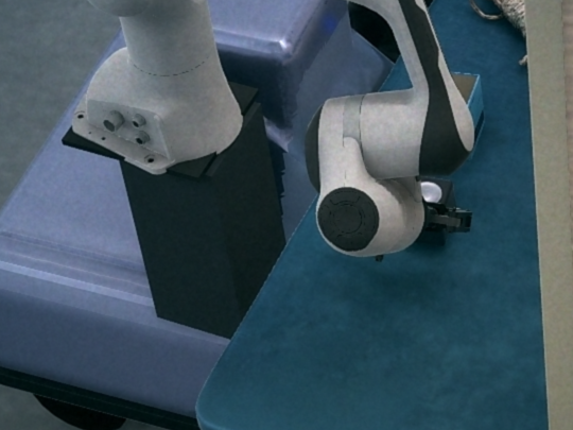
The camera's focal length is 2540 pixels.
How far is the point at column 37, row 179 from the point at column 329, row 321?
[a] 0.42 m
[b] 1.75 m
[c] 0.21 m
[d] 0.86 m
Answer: d
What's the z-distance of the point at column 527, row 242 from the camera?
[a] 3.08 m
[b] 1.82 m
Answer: a
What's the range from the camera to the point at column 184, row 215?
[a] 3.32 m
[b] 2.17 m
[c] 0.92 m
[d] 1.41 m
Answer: a
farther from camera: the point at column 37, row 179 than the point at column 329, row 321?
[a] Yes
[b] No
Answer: a
